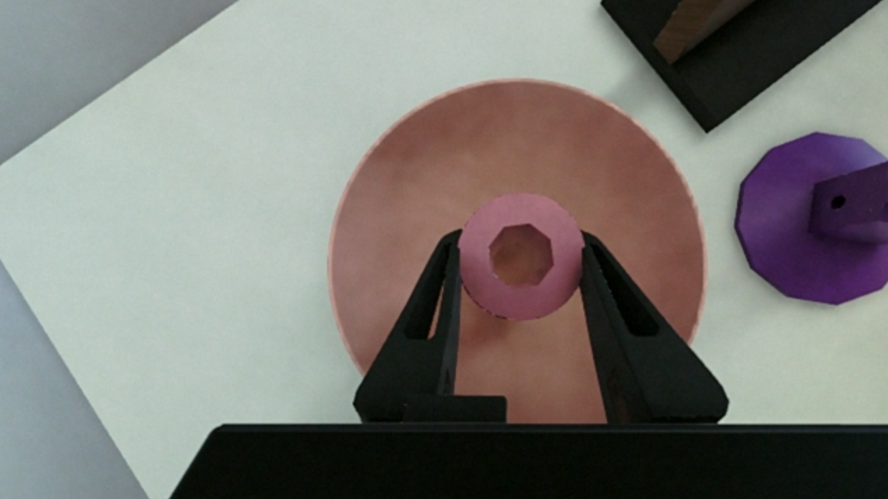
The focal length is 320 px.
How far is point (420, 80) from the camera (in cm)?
20.1
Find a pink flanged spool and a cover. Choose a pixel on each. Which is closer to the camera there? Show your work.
Pink flanged spool: at (498, 224), depth ≈ 11.0 cm
Cover: at (828, 252), depth ≈ 17.6 cm
Comparison: 11.0 < 17.6
Answer: pink flanged spool
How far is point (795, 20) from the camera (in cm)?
18.4
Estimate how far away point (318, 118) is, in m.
0.20
